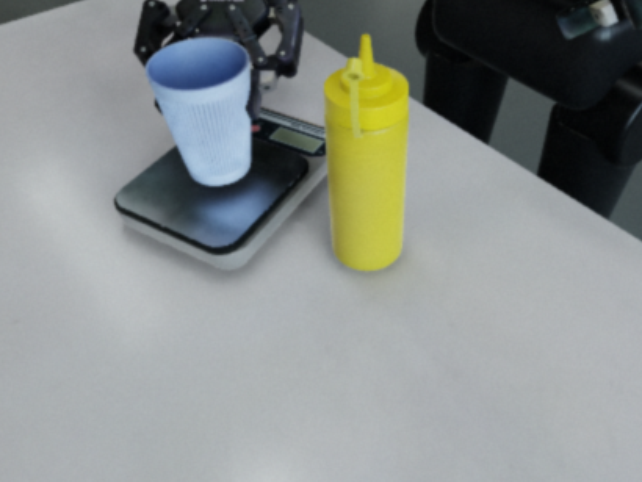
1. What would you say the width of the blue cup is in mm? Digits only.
68
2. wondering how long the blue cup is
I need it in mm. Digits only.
121
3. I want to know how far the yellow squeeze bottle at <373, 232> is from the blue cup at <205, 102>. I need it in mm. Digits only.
166
